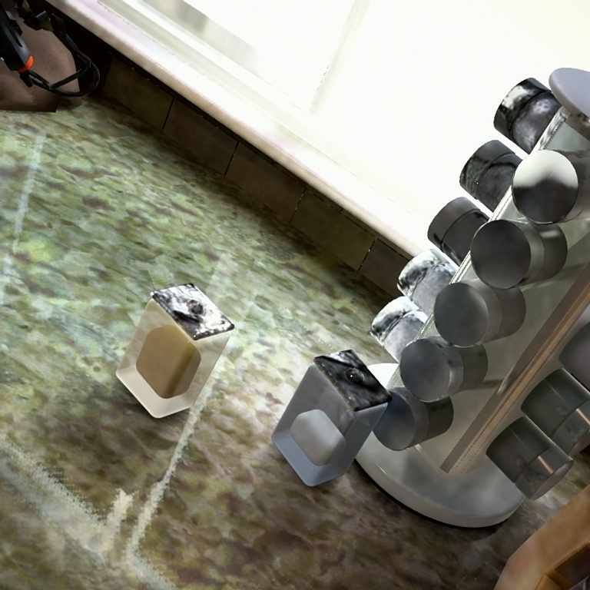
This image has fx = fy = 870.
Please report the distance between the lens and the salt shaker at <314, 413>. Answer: 0.668 meters.
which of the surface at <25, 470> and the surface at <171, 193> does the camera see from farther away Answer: The surface at <171, 193>.
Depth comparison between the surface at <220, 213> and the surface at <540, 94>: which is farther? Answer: The surface at <220, 213>.
